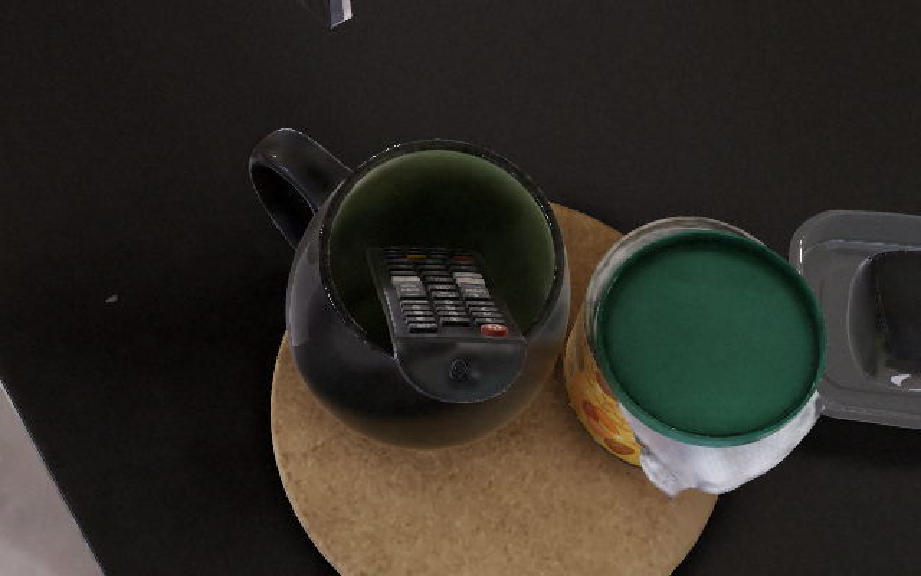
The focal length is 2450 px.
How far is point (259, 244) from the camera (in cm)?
99.4
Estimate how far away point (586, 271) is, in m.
0.993
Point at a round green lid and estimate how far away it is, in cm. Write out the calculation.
Pixel: (723, 307)
Endpoints: (594, 339), (827, 339)
Size in pixels = 827 − 594 = 233 px
Real size ≈ 8.8 cm
Depth = focal length × real size / size in pixels = 2450 × 8.8 / 233 = 92.5 cm
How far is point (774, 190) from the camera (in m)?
1.025
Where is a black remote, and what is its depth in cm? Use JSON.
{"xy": [466, 314], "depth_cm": 83.0}
